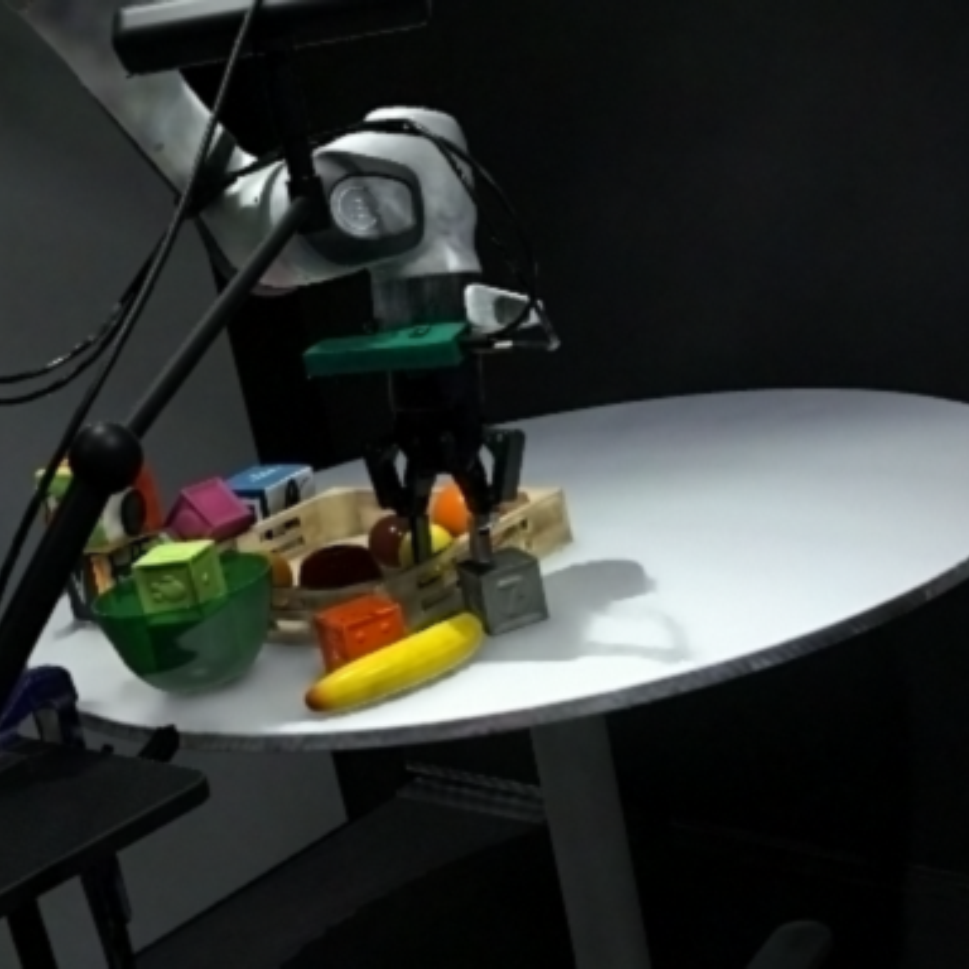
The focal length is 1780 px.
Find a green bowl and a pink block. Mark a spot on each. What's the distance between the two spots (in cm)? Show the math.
Green bowl: at (193, 647), depth ~ 143.9 cm
Pink block: at (205, 516), depth ~ 171.1 cm
Offset in the image plane ~ 10.7 cm
Depth offset = 171.1 - 143.9 = 27.2 cm
Straight-line distance = sqrt(offset in the image plane**2 + depth offset**2) = sqrt(10.7**2 + 27.2**2) = 29.2 cm
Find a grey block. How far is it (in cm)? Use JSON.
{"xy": [490, 599], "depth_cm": 146.3}
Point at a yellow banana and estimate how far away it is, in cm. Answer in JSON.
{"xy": [407, 667], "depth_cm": 137.1}
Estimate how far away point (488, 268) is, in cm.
259.2
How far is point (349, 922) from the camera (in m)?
2.647
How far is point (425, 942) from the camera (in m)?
2.543
